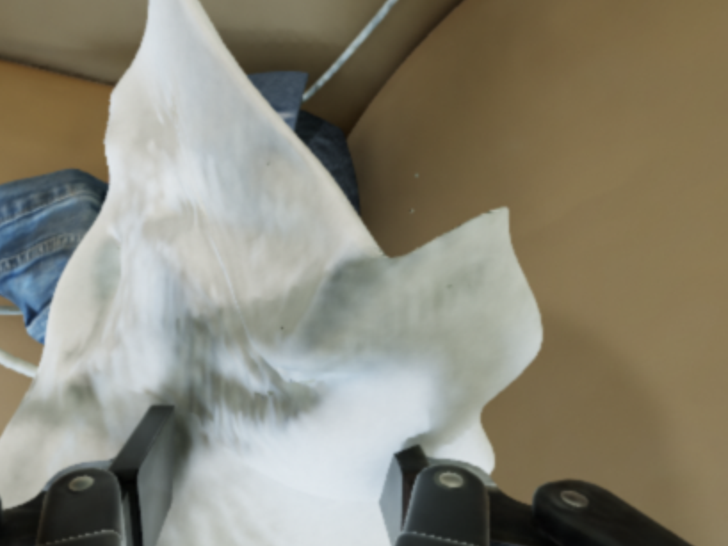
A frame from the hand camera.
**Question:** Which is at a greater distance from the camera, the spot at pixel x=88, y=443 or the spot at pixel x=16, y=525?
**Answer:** the spot at pixel x=88, y=443

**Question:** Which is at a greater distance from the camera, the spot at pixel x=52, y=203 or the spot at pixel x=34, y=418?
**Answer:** the spot at pixel x=52, y=203

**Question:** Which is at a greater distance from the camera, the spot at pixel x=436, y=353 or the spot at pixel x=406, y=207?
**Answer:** the spot at pixel x=406, y=207

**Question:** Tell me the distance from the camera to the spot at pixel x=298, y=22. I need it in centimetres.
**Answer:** 47.8 centimeters

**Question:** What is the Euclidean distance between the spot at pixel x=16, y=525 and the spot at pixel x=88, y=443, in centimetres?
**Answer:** 4.3 centimeters

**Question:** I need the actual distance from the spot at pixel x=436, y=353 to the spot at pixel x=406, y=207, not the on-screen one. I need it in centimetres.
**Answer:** 39.0 centimeters

